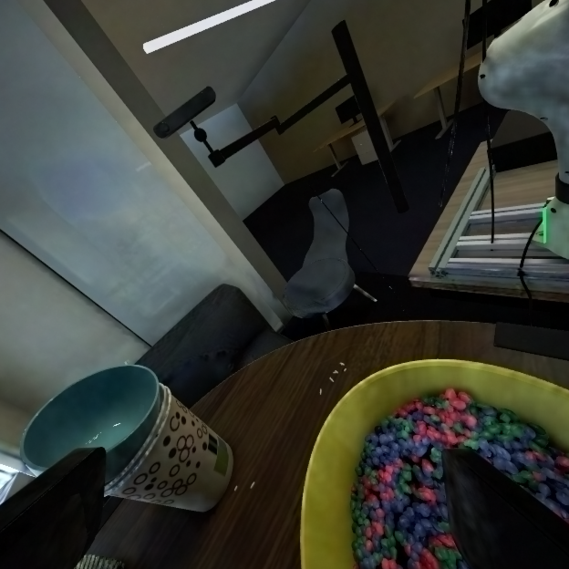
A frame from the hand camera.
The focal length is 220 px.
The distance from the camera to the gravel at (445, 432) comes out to 16 centimetres.
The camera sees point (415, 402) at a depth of 18 centimetres.
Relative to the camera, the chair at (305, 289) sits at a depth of 150 centimetres.
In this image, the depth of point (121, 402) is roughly 24 centimetres.
